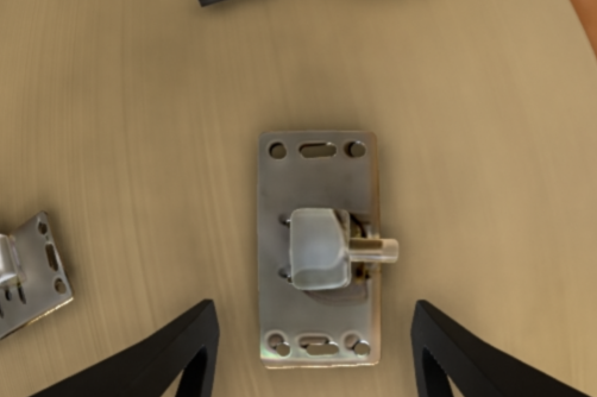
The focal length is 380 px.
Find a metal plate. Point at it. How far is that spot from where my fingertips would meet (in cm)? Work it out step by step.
Where the fingertips would meet: pixel (314, 316), depth ≈ 11.5 cm
Metal plate: pixel (340, 312), depth ≈ 11.9 cm
Forward = object depth − fingertip depth = 11.9 − 11.5 = 0.4 cm
Right of the fingertips ≈ 0.8 cm
Down from the fingertips ≈ -0.1 cm
Total distance = √(forward² + right² + down²) = √(0.4² + 0.8² + (-0.1)²) = 0.9 cm
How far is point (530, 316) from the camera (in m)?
0.124
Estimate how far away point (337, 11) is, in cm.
12.9
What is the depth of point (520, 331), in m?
0.124
